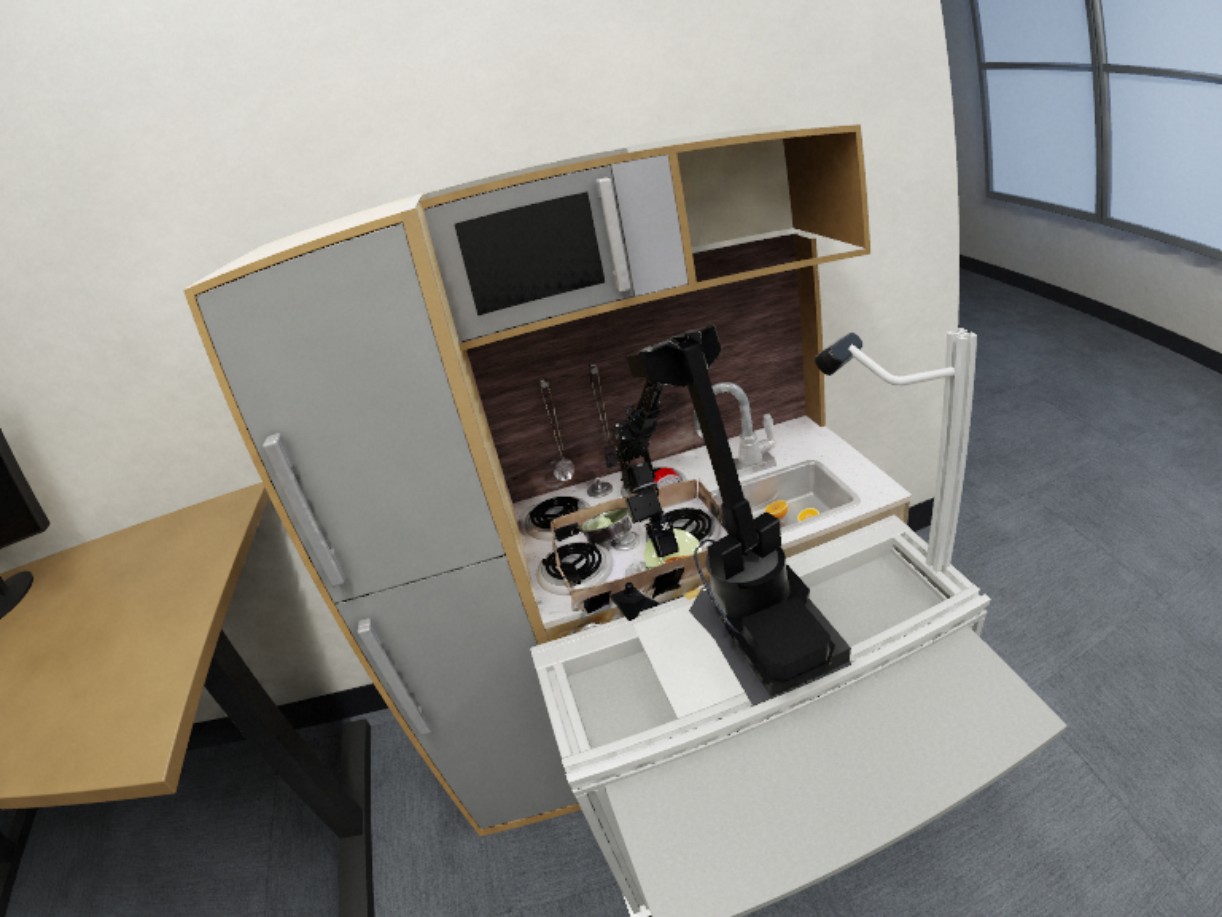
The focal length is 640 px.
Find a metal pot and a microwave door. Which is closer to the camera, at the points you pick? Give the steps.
Metal pot: at (622, 522), depth ≈ 105.6 cm
Microwave door: at (516, 242), depth ≈ 80.9 cm
Depths: 80.9 < 105.6
Closer to the camera: microwave door
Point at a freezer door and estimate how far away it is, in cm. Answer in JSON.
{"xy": [398, 459], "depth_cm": 77.0}
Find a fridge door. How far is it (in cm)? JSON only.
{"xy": [414, 642], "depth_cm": 90.4}
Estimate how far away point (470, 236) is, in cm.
78.9
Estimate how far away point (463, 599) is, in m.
0.891
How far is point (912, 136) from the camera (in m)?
1.213
